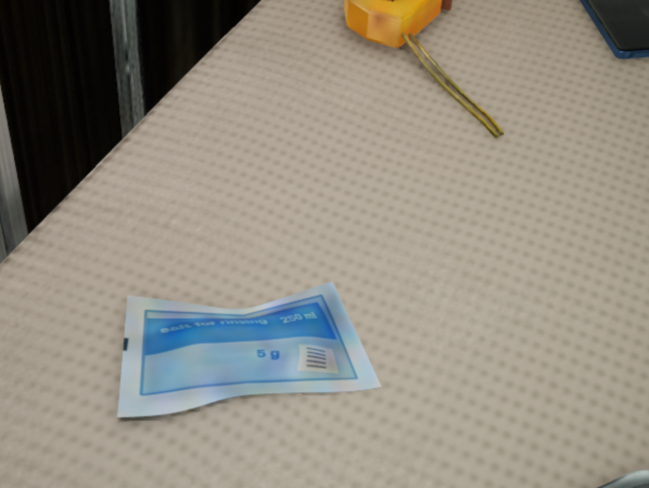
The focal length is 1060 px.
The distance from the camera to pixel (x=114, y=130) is 157.5 cm.
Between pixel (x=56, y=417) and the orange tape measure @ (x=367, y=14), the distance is 40.9 cm.
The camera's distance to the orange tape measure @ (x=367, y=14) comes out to 82.1 cm.
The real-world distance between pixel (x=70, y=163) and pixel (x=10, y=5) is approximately 32.6 cm.
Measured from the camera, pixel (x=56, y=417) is 57.2 cm away.
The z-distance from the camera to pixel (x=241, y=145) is 74.0 cm.
